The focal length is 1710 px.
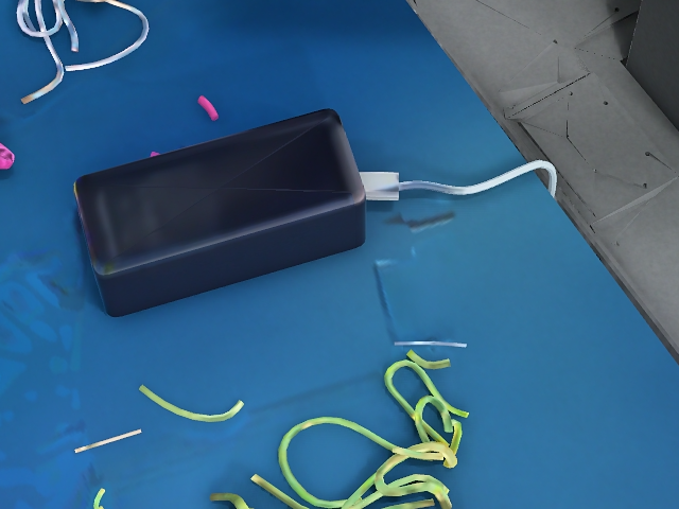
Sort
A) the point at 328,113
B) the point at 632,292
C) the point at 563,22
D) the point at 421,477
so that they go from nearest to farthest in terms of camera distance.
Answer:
the point at 421,477
the point at 328,113
the point at 632,292
the point at 563,22

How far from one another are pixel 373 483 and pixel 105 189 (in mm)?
183

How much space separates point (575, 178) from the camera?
4.673 ft

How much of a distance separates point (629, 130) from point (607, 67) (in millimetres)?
69

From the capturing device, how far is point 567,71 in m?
1.477

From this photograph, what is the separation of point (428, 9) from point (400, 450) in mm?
804

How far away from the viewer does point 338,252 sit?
0.827 meters

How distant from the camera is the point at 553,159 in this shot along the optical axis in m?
1.433

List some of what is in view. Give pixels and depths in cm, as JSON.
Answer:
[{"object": "black power bank", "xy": [194, 217], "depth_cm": 78.7}, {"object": "white cable", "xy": [402, 186], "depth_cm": 82.6}]

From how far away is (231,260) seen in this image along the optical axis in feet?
2.621

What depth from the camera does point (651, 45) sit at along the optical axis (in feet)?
4.646

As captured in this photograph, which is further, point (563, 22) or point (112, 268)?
point (563, 22)

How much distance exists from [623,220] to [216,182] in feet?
2.222

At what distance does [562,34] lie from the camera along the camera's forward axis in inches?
58.78

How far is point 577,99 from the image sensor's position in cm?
146.1

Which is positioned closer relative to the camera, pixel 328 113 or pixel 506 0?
pixel 328 113

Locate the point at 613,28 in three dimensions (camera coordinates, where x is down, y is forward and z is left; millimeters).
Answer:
(-198, 1499, -240)

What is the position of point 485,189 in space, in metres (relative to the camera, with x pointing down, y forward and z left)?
(-0.032, 0.838, -0.071)
